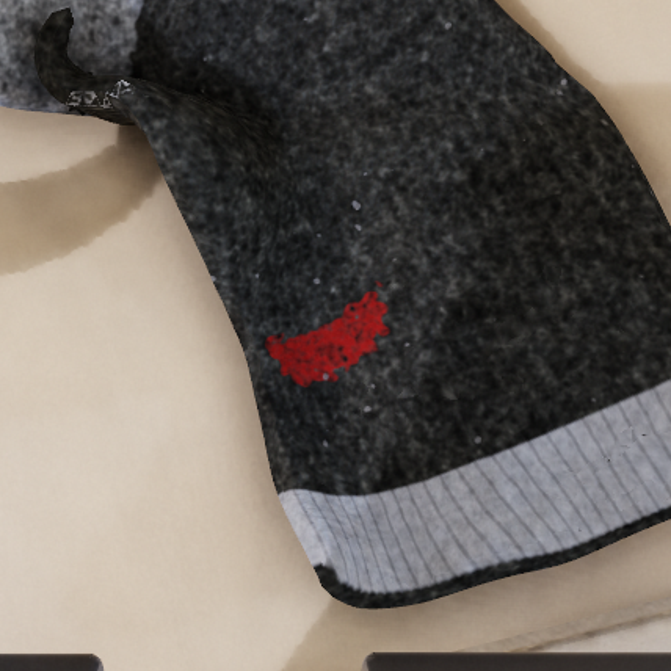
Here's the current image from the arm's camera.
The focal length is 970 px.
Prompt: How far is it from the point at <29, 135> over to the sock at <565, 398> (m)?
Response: I'd say 0.094 meters.

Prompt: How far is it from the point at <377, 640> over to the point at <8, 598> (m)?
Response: I'd say 0.061 meters.

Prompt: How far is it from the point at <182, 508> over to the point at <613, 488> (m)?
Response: I'd say 0.067 meters.

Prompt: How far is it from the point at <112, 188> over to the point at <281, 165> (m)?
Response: I'd say 0.029 meters.

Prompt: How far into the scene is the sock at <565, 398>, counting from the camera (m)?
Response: 0.149 meters or so.

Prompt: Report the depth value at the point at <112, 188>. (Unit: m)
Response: Around 0.157 meters.

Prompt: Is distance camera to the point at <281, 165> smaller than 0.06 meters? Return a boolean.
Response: False

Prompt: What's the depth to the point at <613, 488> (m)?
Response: Close to 0.145 meters.

